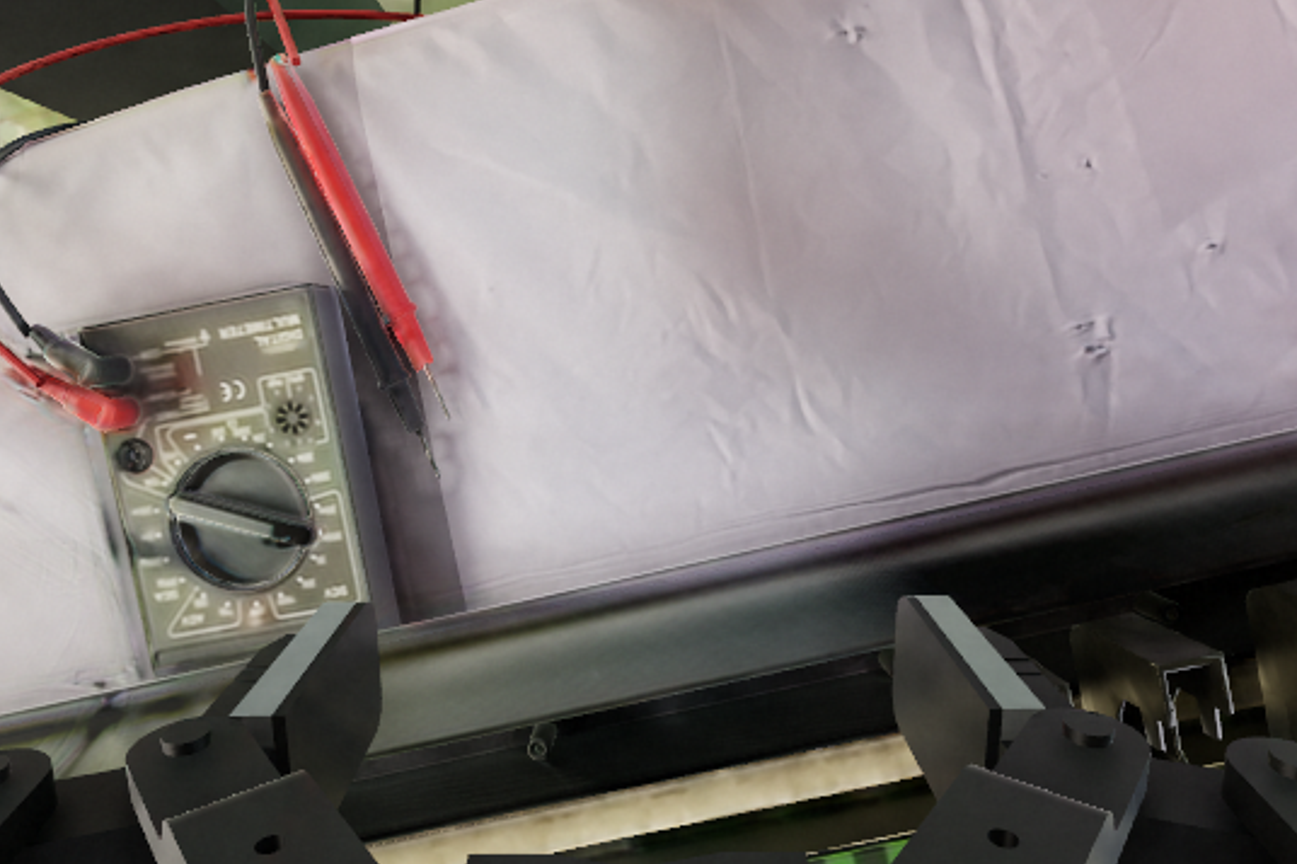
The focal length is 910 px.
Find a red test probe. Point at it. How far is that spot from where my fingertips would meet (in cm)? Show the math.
Where the fingertips would meet: at (635, 642), depth ≈ 15.0 cm
Red test probe: at (315, 136), depth ≈ 25.2 cm
Ahead = object depth - fingertip depth = 25.2 - 15.0 = 10.2 cm
Right of the fingertips ≈ -8.7 cm
Down from the fingertips ≈ -11.6 cm
Straight-line distance = √(ahead² + right² + down²) = √(10.2² + (-8.7)² + (-11.6)²) = 17.7 cm
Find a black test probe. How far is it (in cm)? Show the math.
Location: (308, 180)
Edge pixels: (259, 94), (440, 476)
Span in pixels = √((440 - 259)² + (476 - 94)²) = 423 px
Actual span ≈ 11.6 cm
Distance = focal length · actual span / span in pixels = 910 · 11.6 / 423 = 25.0 cm
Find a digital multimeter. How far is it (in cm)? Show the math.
Location: (235, 470)
Edge pixels: (113, 498), (367, 450)
Span in pixels = √((367 - 113)² + (498 - 450)²) = 258 px
Actual span ≈ 6.8 cm
Distance = focal length · actual span / span in pixels = 910 · 6.8 / 258 = 24.0 cm
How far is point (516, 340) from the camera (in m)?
0.259
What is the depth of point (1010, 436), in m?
0.257
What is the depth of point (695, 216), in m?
0.255
